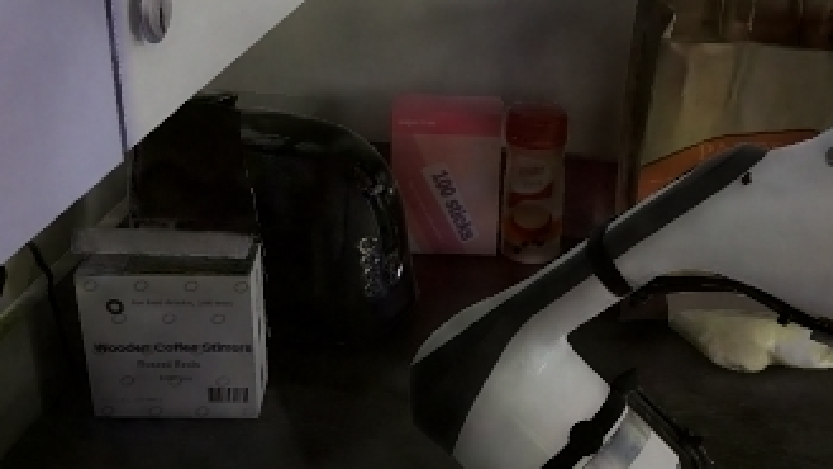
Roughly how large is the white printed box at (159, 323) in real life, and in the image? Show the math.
Real size ≈ 15.4 cm
Endpoints: (81, 323), (265, 323)
Size in pixels = 265 − 81 = 184 px
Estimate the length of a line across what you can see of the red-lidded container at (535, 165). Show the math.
Real size ≈ 17.9 cm
Endpoints: (533, 263), (537, 101)
Size in pixels = √((537 − 533)² + (263 − 101)²) = 162 px
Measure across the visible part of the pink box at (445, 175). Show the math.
Real size ≈ 17.6 cm
Endpoints: (445, 96), (445, 252)
Size in pixels = 252 − 96 = 156 px
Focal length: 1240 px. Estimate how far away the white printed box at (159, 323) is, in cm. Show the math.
Distance from the camera = focal length × real size ÷ size in pixels = 1240 × 15.4 ÷ 184 = 103.8 cm
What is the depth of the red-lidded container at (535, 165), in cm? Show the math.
Distance from the camera = focal length × real size ÷ size in pixels = 1240 × 17.9 ÷ 162 = 137.0 cm
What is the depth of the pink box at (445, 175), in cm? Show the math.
Distance from the camera = focal length × real size ÷ size in pixels = 1240 × 17.6 ÷ 156 = 139.9 cm
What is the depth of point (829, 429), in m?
1.14
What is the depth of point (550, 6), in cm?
137.1
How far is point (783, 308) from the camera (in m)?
0.68
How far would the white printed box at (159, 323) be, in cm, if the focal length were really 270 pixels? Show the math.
Distance from the camera = focal length × real size ÷ size in pixels = 270 × 15.4 ÷ 184 = 22.6 cm
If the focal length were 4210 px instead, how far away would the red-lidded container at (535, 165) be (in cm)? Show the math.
Distance from the camera = focal length × real size ÷ size in pixels = 4210 × 17.9 ÷ 162 = 465.2 cm
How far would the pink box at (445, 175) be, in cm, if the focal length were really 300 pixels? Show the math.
Distance from the camera = focal length × real size ÷ size in pixels = 300 × 17.6 ÷ 156 = 33.8 cm
